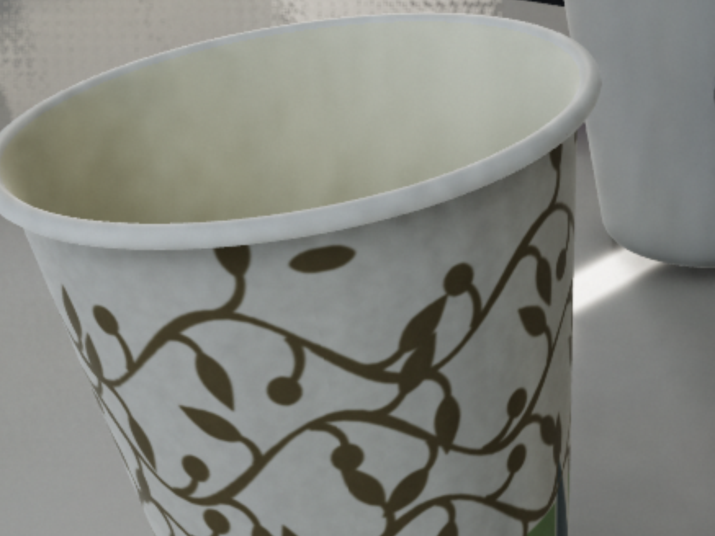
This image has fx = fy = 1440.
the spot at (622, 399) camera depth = 34 cm
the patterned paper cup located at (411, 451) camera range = 19 cm
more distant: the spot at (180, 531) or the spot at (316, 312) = the spot at (180, 531)
